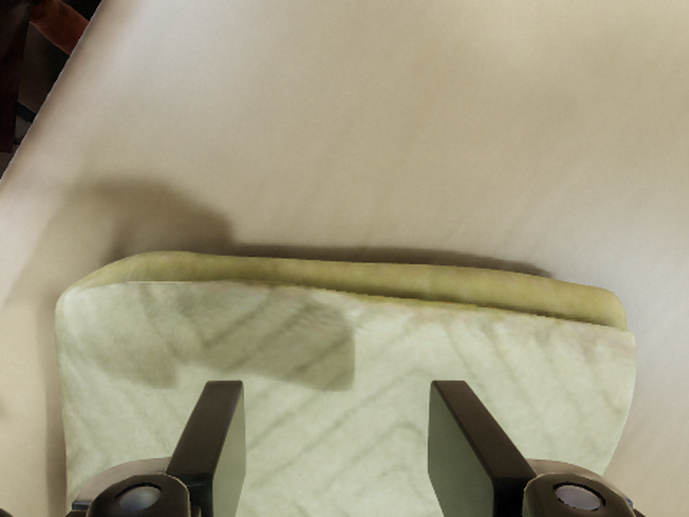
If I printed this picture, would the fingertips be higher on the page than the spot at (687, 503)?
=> Yes.
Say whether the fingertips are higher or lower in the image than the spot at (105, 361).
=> The fingertips are lower in the image.
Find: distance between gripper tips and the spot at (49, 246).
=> Around 0.116 m to the spot at (49, 246).
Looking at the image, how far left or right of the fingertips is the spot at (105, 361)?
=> Close to 0.060 m left.
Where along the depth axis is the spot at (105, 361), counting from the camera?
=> It's roughly 0.138 m from the lens.
